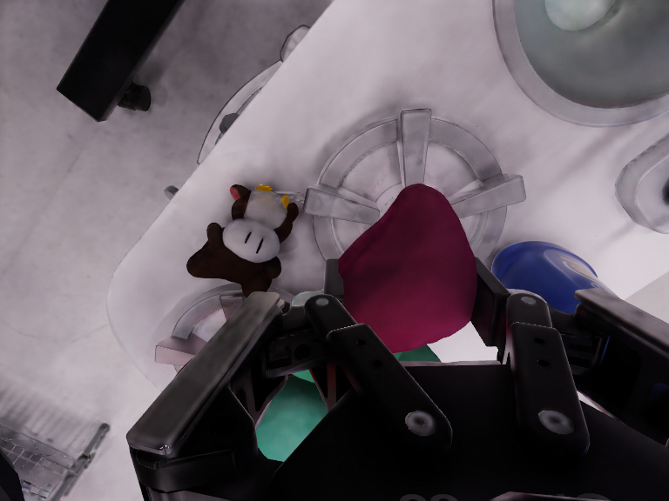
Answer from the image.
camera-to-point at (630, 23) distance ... 10 inches
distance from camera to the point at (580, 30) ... 11 inches
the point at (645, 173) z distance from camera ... 9 inches
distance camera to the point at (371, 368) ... 3 inches
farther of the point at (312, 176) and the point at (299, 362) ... the point at (312, 176)
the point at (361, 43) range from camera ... 9 inches
